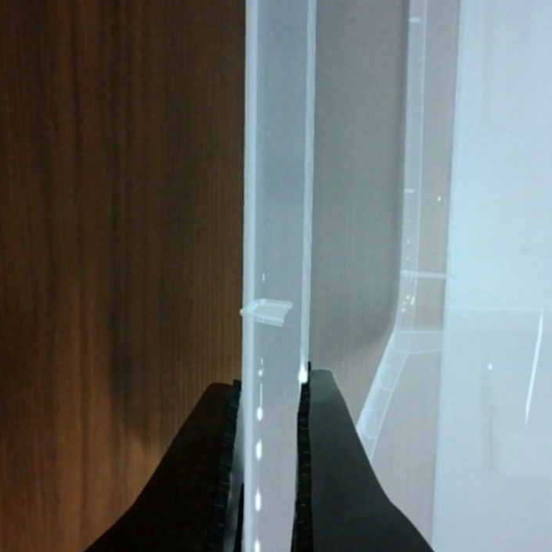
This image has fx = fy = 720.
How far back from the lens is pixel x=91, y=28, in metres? That's 0.125 metres.
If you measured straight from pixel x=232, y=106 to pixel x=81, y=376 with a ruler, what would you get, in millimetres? 81 millimetres or so.
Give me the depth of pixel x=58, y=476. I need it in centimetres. Somewhere near 12.7 centimetres.
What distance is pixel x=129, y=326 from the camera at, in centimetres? Roughly 14.4 centimetres.
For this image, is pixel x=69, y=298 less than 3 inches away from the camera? Nope.
